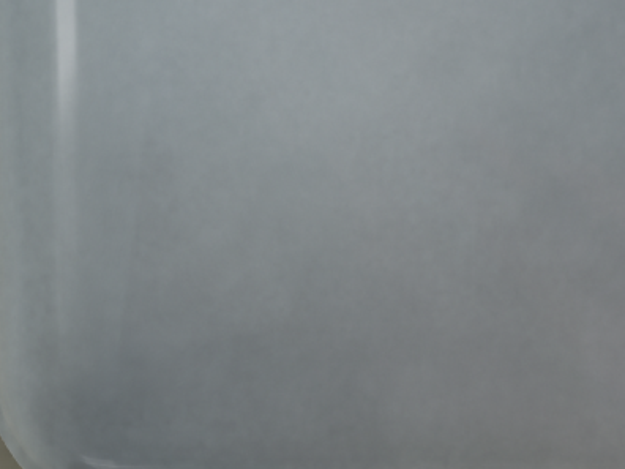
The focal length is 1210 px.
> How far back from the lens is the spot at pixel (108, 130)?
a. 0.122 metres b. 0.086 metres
a. 0.122 metres
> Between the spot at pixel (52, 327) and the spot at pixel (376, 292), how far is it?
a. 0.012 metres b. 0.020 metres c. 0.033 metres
c. 0.033 metres
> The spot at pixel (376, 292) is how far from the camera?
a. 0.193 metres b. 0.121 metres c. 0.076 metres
b. 0.121 metres
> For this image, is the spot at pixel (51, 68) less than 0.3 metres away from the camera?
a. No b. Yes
b. Yes
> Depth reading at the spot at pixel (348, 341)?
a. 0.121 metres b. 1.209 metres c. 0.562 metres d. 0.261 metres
a. 0.121 metres
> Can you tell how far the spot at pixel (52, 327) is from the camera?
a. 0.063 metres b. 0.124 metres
b. 0.124 metres
